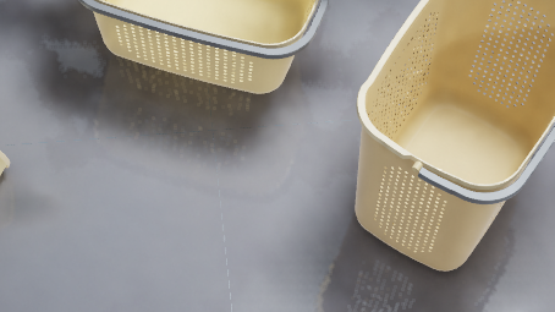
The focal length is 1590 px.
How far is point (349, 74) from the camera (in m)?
2.38
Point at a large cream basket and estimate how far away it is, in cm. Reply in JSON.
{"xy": [477, 162], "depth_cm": 231.0}
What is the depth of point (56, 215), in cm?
224.7
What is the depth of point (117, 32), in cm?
223.2
